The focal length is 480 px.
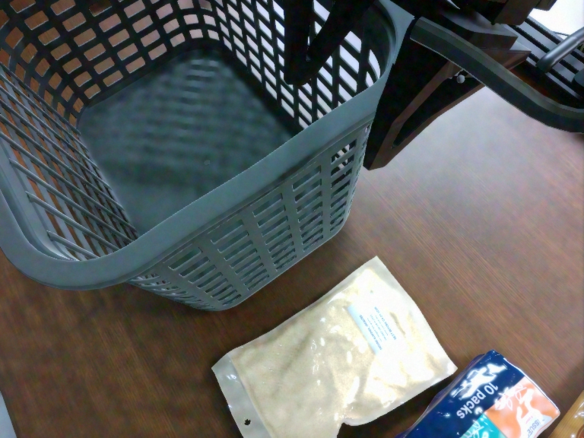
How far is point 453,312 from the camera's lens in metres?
0.51

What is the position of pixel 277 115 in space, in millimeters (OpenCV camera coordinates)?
(-19, -131, 610)

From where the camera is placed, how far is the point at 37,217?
31.9cm

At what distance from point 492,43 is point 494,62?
7.1 cm

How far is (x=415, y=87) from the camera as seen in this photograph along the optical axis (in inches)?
7.02

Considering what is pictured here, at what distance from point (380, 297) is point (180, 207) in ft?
0.84

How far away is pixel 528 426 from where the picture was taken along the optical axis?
408 mm

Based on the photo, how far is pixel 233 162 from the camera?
0.59 metres

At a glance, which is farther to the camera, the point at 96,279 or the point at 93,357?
the point at 93,357

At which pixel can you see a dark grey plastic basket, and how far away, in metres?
(204,217), 0.275 metres

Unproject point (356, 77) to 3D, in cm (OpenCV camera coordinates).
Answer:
(5.4, -11.9, 40.2)

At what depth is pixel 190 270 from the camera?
53.7 cm

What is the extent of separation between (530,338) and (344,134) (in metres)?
0.33

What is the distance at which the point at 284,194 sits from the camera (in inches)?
13.86

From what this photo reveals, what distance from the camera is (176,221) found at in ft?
0.91

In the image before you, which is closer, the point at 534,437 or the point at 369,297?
the point at 534,437

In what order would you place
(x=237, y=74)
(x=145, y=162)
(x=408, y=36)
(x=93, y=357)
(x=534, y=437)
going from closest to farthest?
(x=408, y=36) → (x=534, y=437) → (x=93, y=357) → (x=145, y=162) → (x=237, y=74)

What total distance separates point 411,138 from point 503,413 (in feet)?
0.99
